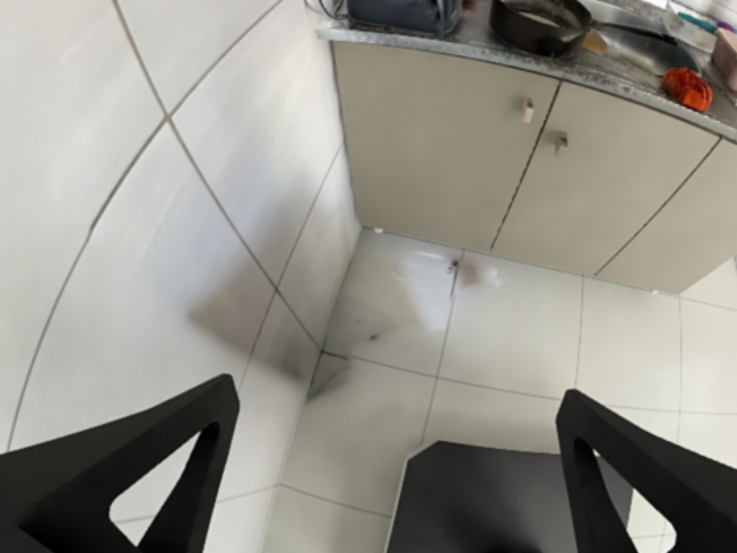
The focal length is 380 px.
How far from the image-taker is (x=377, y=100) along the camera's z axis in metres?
0.745

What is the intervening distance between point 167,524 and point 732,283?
1.953 metres

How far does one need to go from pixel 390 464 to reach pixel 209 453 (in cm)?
108.3

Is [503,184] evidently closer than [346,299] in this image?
Yes

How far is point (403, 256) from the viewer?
1.313 meters

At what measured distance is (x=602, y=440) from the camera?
7.5 cm

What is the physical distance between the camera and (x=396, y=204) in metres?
1.086

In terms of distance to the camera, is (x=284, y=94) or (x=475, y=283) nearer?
(x=284, y=94)

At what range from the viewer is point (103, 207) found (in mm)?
297

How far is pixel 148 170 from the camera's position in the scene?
1.126 ft

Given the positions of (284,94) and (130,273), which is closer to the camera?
(130,273)

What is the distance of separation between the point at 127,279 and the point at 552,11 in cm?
83.7

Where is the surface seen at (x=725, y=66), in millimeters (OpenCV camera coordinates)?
(796, -454, 487)

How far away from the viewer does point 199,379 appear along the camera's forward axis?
0.535 meters

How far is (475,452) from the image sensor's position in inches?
32.17

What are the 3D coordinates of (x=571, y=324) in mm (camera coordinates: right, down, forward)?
(683, 176, 1164)

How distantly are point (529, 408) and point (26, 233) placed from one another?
48.37 inches
